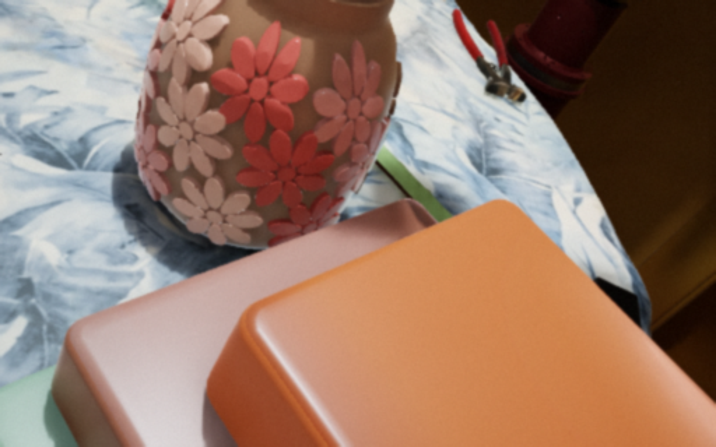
Which of the red handled cutters near (519,95) and the point at (188,176) is the camera farther from?
The red handled cutters near (519,95)
Has the point at (487,134) got more than 50 centimeters of space between it and the camera? Return a boolean.
True
is the camera less than 46 centimeters away from the point at (508,123)
Return a boolean.
False
Where along the depth axis is the point at (414,126), counting from the camera in cm?
About 62.9 centimeters
